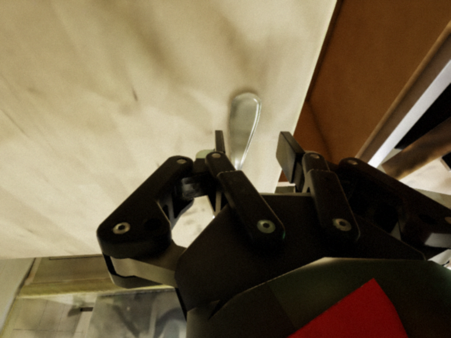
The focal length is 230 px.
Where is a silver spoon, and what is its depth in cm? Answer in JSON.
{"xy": [249, 120], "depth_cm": 16.9}
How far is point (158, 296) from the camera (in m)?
0.786
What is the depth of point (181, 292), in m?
0.066
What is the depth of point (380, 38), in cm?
24.5
